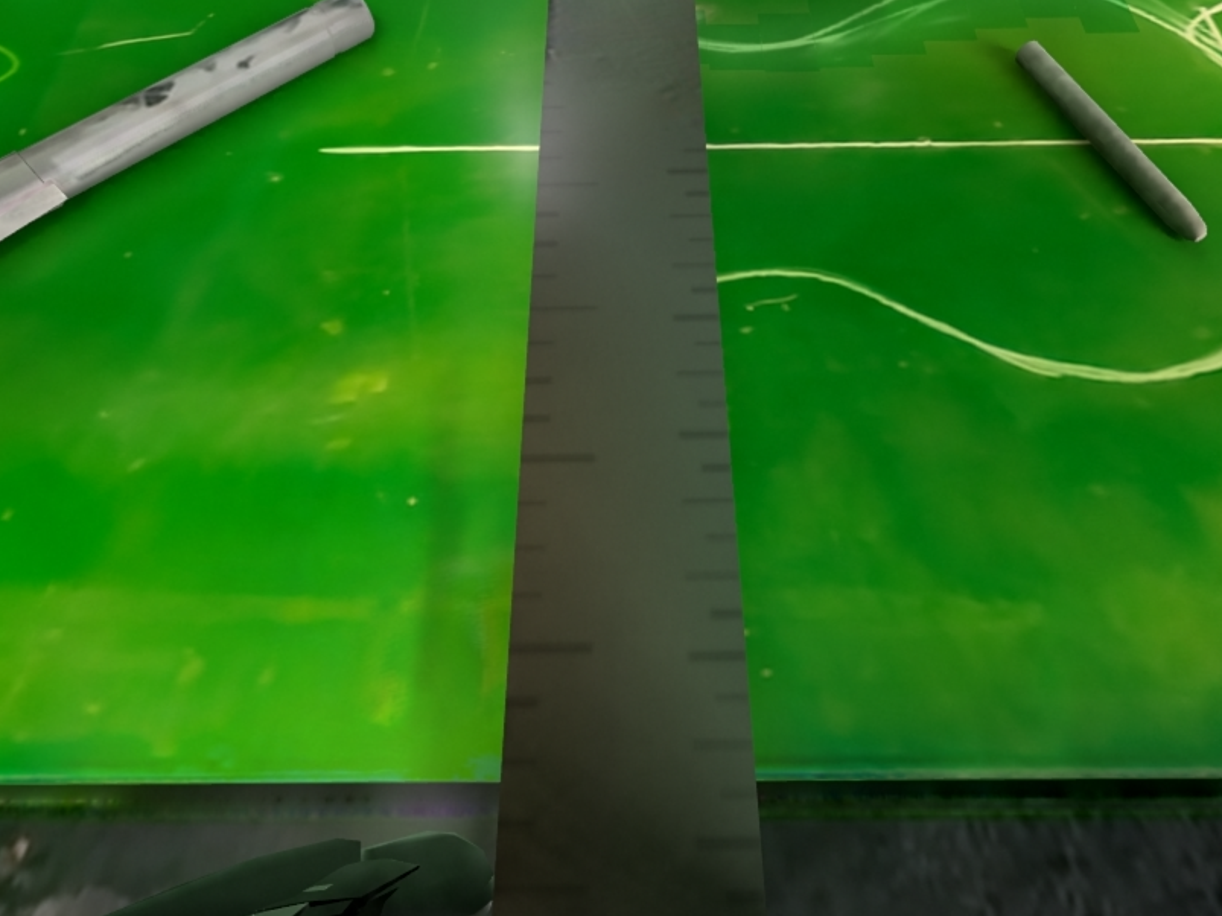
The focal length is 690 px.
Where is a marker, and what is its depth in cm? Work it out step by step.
Location: (302, 32)
Edges: (39, 177), (368, 10)
Apparent size = sqrt((368 - 39)^2 + (177 - 10)^2) = 369 px
Actual size: about 9.2 cm
Distance from the camera = focal length * actual size / apparent size = 690 * 9.2 / 369 = 17.2 cm
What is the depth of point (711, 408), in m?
0.096
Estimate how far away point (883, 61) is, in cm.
19.1
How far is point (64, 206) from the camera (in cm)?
17.2
